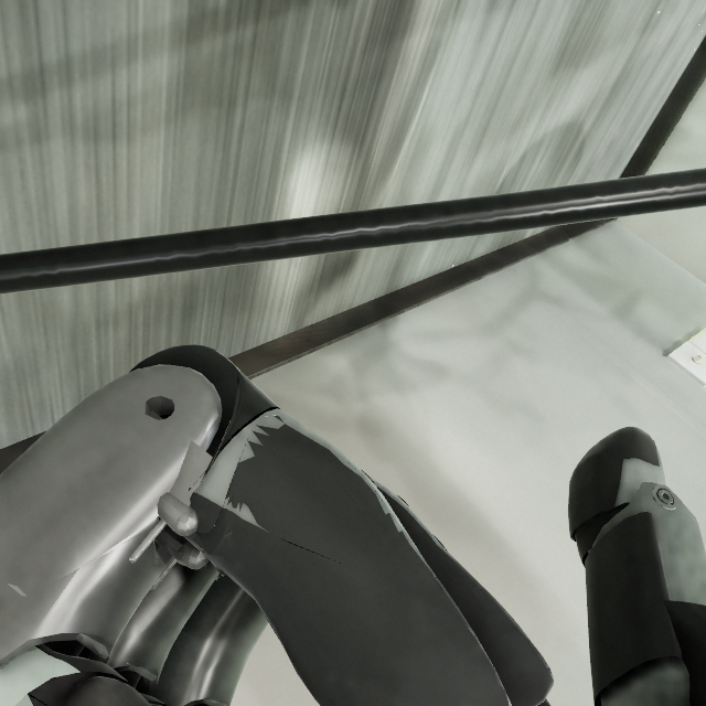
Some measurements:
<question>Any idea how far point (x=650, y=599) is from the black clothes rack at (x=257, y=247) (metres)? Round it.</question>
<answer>Roughly 0.29 metres.</answer>
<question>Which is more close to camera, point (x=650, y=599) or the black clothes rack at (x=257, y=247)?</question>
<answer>Going with point (x=650, y=599).</answer>
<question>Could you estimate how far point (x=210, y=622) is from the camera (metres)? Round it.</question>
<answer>Looks like 0.08 metres.</answer>
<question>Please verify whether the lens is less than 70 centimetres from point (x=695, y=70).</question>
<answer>No</answer>
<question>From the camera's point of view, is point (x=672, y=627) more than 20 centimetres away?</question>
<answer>No</answer>
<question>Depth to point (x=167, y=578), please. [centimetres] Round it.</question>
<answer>It's 6 centimetres away.</answer>
